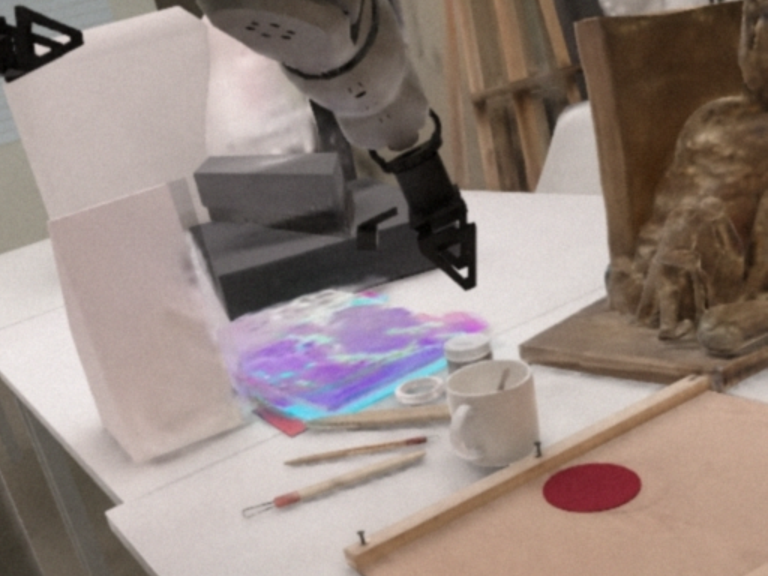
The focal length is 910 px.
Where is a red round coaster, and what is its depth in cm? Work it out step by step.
Location: (599, 483)
Endpoints: (543, 488), (640, 488)
Span in the image = 640 - 543 = 97 px
True span: about 8.9 cm
Distance from the camera = focal length * true span / span in the image = 910 * 8.9 / 97 = 83.5 cm
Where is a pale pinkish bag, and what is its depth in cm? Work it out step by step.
Location: (138, 291)
Endpoints: (111, 201), (185, 445)
Span in the image = sqrt((185 - 111)^2 + (445 - 201)^2) = 255 px
True span: about 33.0 cm
Distance from the camera = focal length * true span / span in the image = 910 * 33.0 / 255 = 117.8 cm
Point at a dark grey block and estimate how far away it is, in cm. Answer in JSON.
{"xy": [320, 185], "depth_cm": 163.9}
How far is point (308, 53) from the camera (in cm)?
68.4
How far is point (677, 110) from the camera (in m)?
1.16
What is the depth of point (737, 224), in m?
1.12
